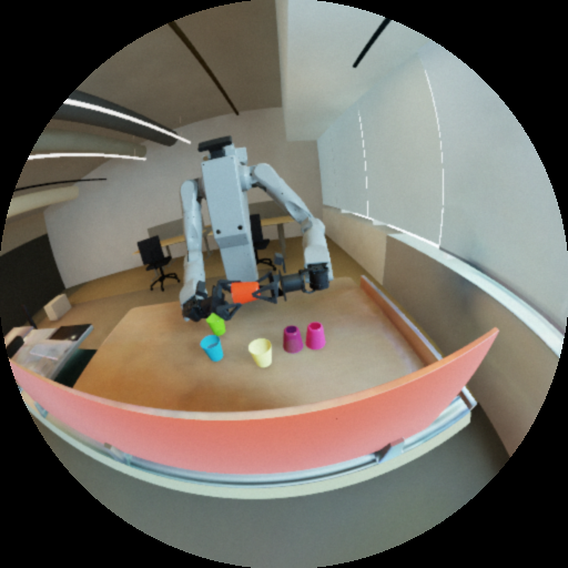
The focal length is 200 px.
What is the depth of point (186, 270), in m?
0.84
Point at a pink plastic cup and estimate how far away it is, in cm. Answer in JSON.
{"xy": [314, 332], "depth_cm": 66.3}
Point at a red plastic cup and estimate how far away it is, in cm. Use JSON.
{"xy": [244, 287], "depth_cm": 60.1}
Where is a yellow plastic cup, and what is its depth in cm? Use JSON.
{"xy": [264, 346], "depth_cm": 66.7}
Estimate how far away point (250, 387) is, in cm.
56.6
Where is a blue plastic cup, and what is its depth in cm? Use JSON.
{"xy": [211, 350], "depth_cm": 63.4}
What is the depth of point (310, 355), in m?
0.67
